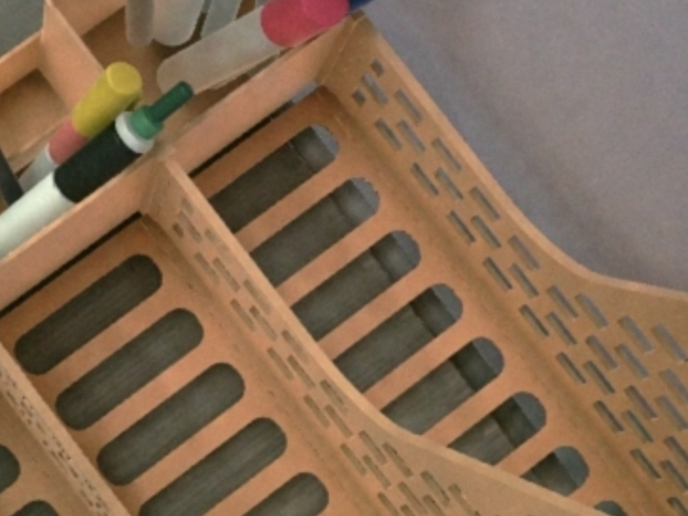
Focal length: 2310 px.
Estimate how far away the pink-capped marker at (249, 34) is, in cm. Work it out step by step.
True size ≈ 1.6 cm
Endpoints: (240, 17), (263, 58)
Apparent size = √((263 - 240)² + (58 - 17)²) = 47 px
Distance from the camera = focal length · true size / apparent size = 2310 · 1.6 / 47 = 78.6 cm
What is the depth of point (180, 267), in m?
0.82
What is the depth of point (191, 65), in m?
0.80
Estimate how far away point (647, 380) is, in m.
0.74
